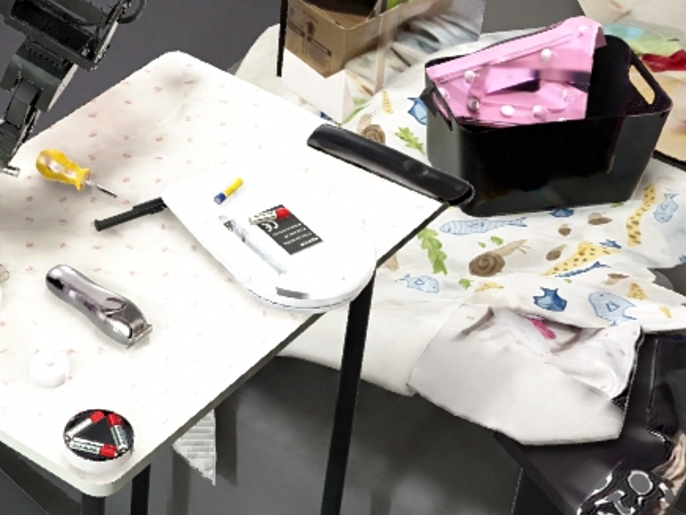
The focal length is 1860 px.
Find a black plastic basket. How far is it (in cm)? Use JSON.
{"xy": [619, 125], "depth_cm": 252.9}
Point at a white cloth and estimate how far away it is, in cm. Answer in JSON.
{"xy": [571, 363], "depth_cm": 227.7}
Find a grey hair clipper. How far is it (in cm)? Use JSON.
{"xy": [88, 295], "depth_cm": 186.4}
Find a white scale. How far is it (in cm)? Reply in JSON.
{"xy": [320, 271], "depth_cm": 189.9}
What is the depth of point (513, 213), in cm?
259.2
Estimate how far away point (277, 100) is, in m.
2.189
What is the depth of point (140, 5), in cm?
179.9
